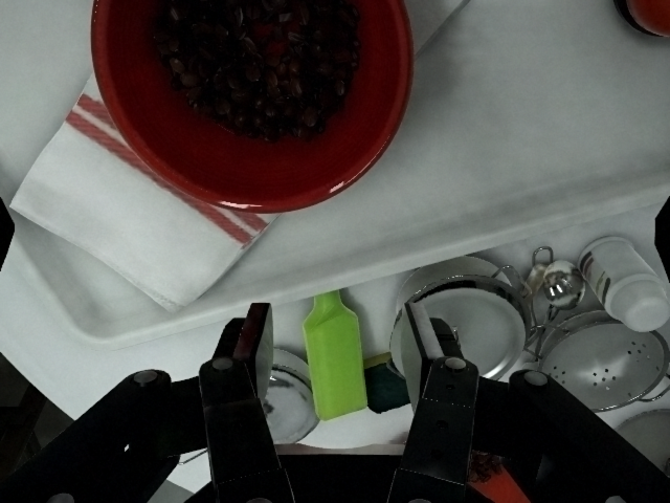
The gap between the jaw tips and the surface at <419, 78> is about 21.0 cm.
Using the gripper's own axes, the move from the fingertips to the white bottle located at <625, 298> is 19.0 cm right, 6.2 cm down and 16.1 cm forward.
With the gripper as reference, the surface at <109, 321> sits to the left.
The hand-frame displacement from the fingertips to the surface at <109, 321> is 17.8 cm left, 10.8 cm down and 22.0 cm forward.
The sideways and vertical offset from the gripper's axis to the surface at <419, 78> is 5.2 cm right and 7.5 cm up.
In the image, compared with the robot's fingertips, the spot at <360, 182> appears higher.
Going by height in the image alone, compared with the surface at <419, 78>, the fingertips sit lower.
